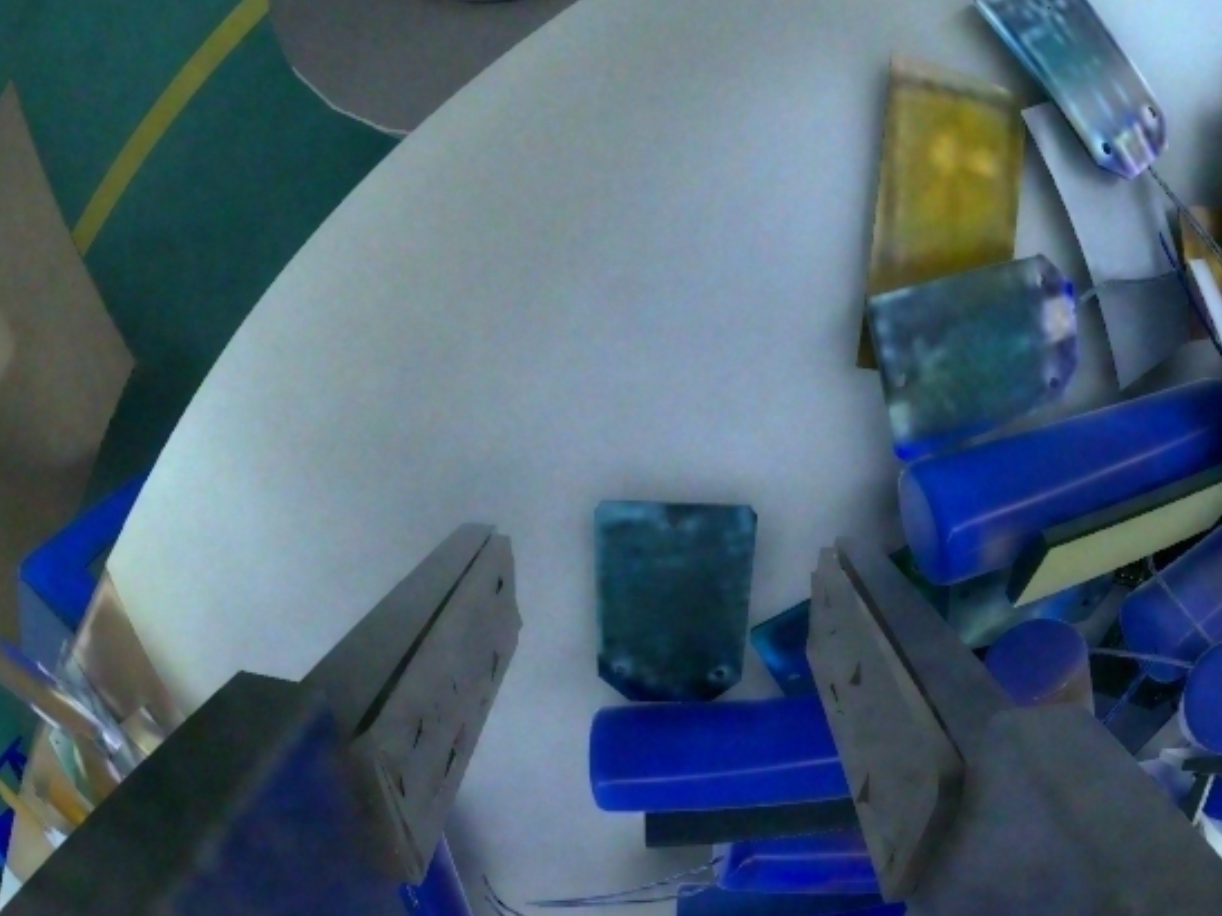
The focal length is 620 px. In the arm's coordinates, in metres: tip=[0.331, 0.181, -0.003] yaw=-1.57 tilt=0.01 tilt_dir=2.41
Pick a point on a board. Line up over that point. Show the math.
Board: pixel (999, 334)
Where the gripper would land: (666, 531)
Offset right in the picture ≈ 0.048 m
Offset up in the picture ≈ 0.033 m
Picture right, in the arm's axes = (cos(yaw), sin(yaw)) = (cos(-1.57), sin(-1.57)) = (0.001, -1.000)
Picture up, in the arm's axes = (-sin(yaw), cos(yaw)) = (1.000, 0.001)
Move = offset right · picture right + offset up · picture up = 0.048 · (0.001, -1.000) + 0.033 · (1.000, 0.001) = (0.033, -0.048) m
Target = tip + move = (0.331, 0.181) + (0.033, -0.048) = (0.364, 0.133) m
Length of the move = √(0.033² + (-0.048)²) = 0.058 m
Lined up already (within 0.02 m)? 0.058 ≥ 0.02, so no
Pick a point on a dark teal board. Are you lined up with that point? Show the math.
Dark teal board: pixel (686, 584)
Where the gripper would land: (666, 531)
Offset right in the picture ≈ 0.003 m
Offset up in the picture ≈ -0.009 m
Picture right, in the arm's axes = (cos(yaw), sin(yaw)) = (cos(-1.57), sin(-1.57)) = (0.001, -1.000)
Picture up, in the arm's axes = (-sin(yaw), cos(yaw)) = (1.000, 0.001)
Move = offset right · picture right + offset up · picture up = 0.003 · (0.001, -1.000) + (-0.009) · (1.000, 0.001) = (-0.009, -0.003) m
Target = tip + move = (0.331, 0.181) + (-0.009, -0.003) = (0.322, 0.178) m
Length of the move = √((-0.009)² + (-0.003)²) = 0.009 m
Lined up (within 0.02 m)? 0.009 < 0.02, so yes
